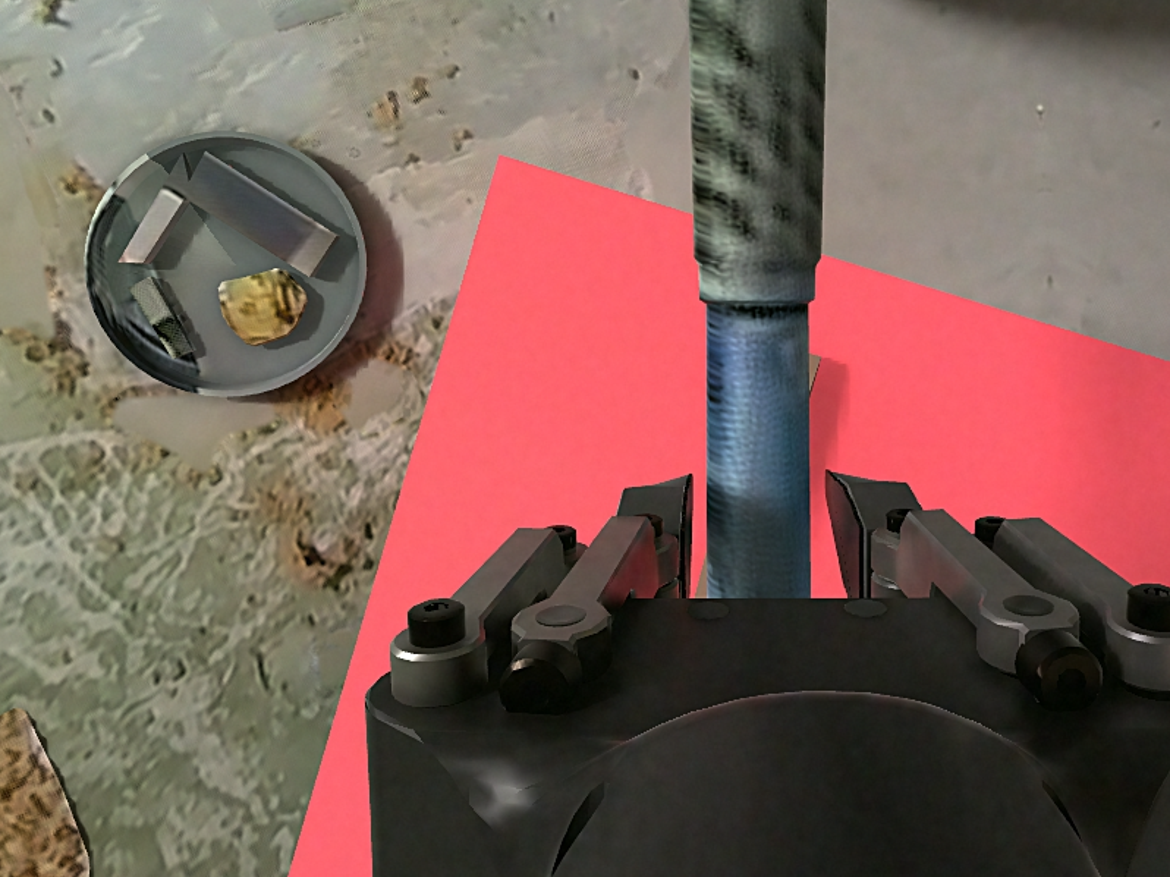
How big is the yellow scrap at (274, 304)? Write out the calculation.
Actual size ≈ 5.5 cm
Opposite edges: (224, 317), (306, 297)
Size in pixels = sqrt((306 - 224)^2 + (317 - 297)^2) = 84 px
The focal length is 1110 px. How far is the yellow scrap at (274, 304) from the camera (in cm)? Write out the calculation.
Distance = focal length * actual size / size in pixels = 1110 * 5.5 / 84 = 72.7 cm
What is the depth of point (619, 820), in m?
0.085
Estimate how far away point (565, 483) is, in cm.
33.0
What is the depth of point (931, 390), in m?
0.347
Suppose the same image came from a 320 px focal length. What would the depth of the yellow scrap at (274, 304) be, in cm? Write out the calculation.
Distance = focal length * actual size / size in pixels = 320 * 5.5 / 84 = 21.0 cm
